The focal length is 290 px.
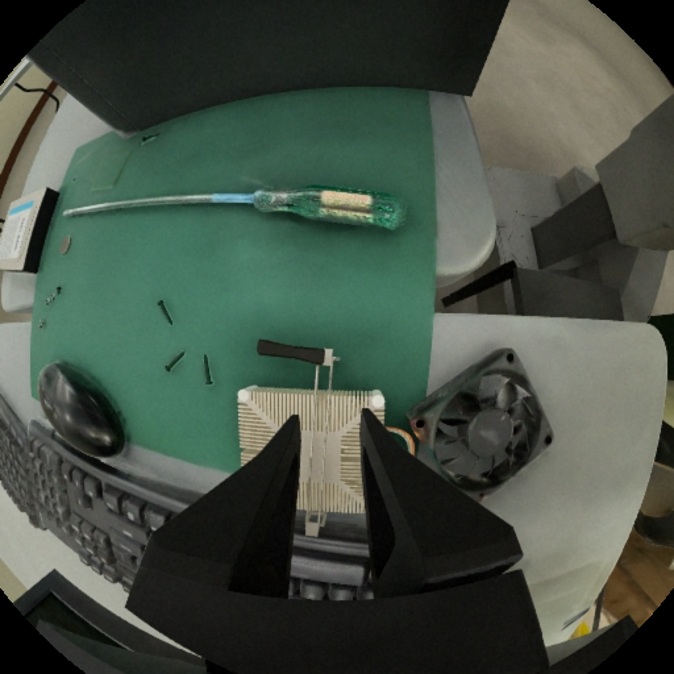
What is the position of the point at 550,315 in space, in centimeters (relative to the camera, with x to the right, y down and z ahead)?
(38.8, -3.9, 42.4)

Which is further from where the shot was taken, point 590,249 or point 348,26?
point 590,249

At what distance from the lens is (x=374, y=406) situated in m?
0.14

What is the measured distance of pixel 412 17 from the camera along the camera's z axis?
9.7 cm

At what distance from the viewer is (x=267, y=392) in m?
0.14

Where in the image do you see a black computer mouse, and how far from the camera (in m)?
[105,439], 0.161 m

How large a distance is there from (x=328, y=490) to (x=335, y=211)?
0.15m

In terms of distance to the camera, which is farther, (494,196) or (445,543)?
(494,196)

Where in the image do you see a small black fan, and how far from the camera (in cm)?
[481,410], 14.4 cm

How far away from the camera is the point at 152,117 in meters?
0.17

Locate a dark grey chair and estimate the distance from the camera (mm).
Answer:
[560, 299], 423 mm

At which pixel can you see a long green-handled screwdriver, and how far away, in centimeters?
[313, 198], 15.0 centimeters

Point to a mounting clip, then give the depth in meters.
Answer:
(312, 356), 0.135 meters

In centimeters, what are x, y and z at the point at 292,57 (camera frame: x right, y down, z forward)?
(-3.2, -20.3, 13.8)

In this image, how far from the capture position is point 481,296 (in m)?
0.79

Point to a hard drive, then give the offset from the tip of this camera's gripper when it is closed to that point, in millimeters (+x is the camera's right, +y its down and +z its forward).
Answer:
(26, 244), offset (-343, -138, 63)

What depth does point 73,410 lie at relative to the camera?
0.510ft

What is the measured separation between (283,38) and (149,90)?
0.397 ft

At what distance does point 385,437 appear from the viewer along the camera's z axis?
0.08m

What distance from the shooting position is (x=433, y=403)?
14.5 centimetres

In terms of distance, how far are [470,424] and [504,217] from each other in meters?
0.72

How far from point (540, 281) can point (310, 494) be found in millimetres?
513

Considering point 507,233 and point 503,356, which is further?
point 507,233
